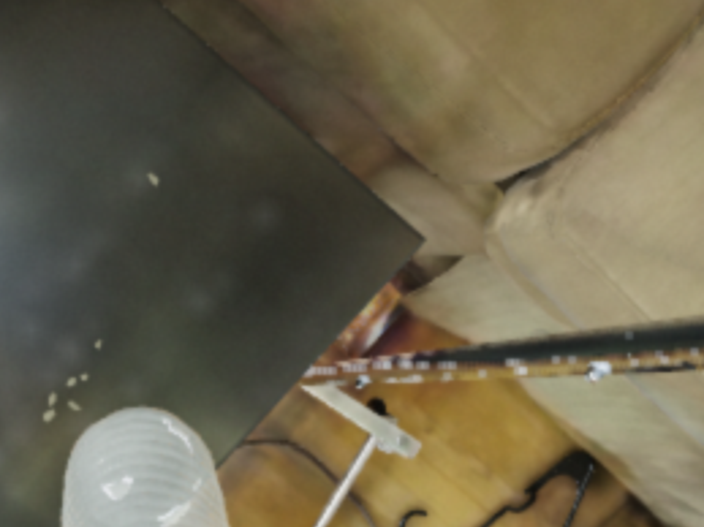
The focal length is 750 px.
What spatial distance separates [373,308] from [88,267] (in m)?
0.590

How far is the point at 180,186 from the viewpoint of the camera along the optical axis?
66.4 centimetres

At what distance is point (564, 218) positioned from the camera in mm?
790

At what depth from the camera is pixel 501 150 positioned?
78.6 cm

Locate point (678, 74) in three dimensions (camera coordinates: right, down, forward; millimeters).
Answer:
(258, -153, 818)

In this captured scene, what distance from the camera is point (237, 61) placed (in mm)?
914

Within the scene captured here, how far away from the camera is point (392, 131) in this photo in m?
0.848

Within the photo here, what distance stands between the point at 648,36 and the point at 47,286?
56.8 centimetres

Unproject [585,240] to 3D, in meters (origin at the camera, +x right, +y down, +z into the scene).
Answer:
(0.190, -0.011, 0.791)

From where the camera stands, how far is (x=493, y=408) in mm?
1222

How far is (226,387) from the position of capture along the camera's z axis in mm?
648

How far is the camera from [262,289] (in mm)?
672

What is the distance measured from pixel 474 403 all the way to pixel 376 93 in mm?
574

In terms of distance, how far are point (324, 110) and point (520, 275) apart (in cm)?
27.7
